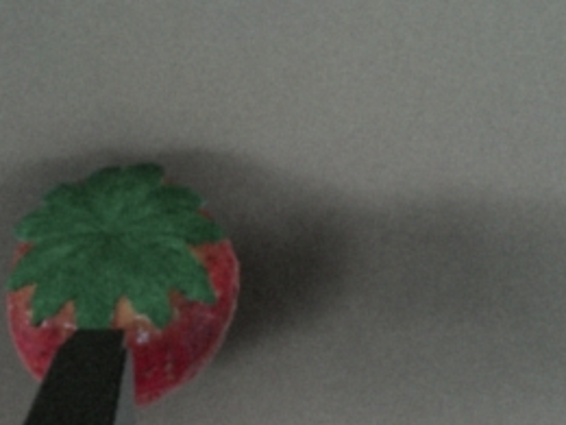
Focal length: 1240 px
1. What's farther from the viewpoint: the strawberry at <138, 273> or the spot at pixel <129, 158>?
the spot at pixel <129, 158>
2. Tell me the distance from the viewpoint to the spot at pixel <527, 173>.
about 18.5 centimeters
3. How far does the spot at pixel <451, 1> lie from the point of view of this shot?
about 17.3 centimeters
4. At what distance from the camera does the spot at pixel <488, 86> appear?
about 17.9 centimeters
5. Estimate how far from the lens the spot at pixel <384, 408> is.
about 20.4 centimeters
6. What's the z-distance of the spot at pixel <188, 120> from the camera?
about 18.0 centimeters
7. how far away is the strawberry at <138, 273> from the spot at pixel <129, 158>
about 3.0 centimeters
